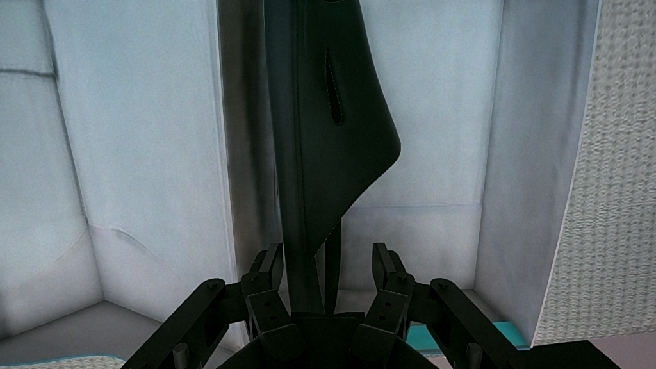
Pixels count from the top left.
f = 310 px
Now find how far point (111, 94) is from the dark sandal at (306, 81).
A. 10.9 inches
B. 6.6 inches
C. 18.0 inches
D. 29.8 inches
B. 6.6 inches
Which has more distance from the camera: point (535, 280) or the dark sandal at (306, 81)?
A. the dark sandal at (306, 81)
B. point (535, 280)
B. point (535, 280)
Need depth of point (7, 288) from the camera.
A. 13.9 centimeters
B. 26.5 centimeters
B. 26.5 centimeters
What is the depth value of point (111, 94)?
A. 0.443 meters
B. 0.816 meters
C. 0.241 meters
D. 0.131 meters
C. 0.241 meters
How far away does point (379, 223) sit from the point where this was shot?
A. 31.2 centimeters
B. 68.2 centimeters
A. 31.2 centimeters
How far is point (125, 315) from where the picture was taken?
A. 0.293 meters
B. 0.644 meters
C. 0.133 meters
A. 0.293 meters
